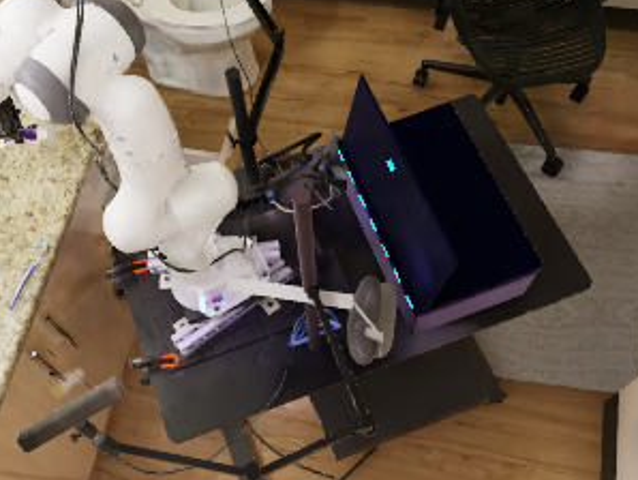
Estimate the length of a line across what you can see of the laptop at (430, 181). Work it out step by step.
True size: about 29.2 cm
Opposite edges: (366, 212), (481, 158)
Apparent size = sqrt((481 - 366)^2 + (212 - 158)^2) = 127 px
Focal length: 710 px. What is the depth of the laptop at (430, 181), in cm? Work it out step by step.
Depth = focal length * true size / apparent size = 710 * 29.2 / 127 = 163.2 cm
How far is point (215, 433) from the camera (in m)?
2.275
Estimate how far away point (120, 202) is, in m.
1.237
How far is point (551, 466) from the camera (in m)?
2.145
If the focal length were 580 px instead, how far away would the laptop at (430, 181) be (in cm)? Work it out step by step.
Depth = focal length * true size / apparent size = 580 * 29.2 / 127 = 133.4 cm
